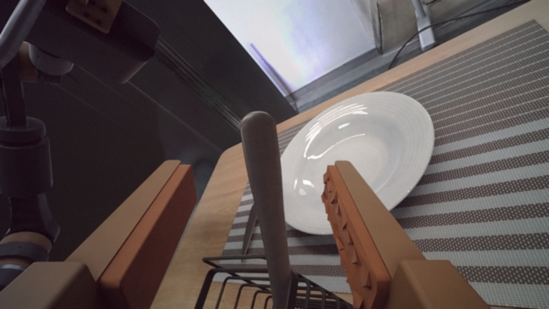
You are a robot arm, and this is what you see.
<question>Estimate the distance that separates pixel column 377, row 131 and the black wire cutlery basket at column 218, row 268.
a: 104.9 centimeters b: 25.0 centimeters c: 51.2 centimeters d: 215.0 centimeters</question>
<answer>b</answer>
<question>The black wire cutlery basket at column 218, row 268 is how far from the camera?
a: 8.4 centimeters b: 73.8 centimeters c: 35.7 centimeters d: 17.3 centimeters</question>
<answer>d</answer>
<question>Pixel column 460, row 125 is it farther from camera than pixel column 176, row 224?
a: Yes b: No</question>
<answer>a</answer>
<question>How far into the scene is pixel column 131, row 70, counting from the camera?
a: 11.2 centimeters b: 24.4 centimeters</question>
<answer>b</answer>
